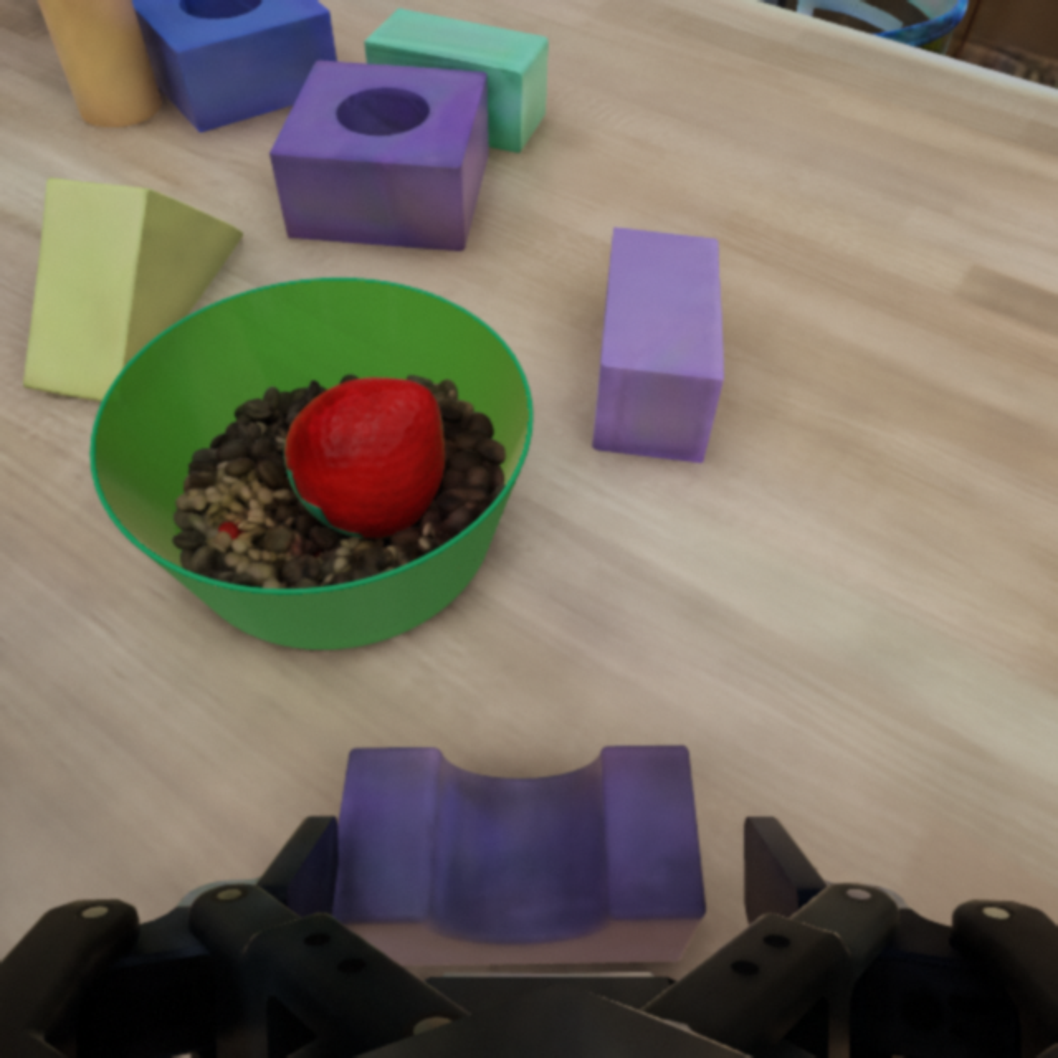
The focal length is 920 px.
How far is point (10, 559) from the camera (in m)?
0.281
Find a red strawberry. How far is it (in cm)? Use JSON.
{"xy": [349, 448], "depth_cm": 24.6}
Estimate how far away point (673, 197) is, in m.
0.408
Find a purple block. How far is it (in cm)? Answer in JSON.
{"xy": [427, 123], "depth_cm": 36.8}
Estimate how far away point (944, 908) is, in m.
0.223
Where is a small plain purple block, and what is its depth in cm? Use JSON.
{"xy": [685, 349], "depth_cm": 28.8}
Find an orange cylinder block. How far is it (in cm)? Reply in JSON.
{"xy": [116, 58], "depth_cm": 41.2}
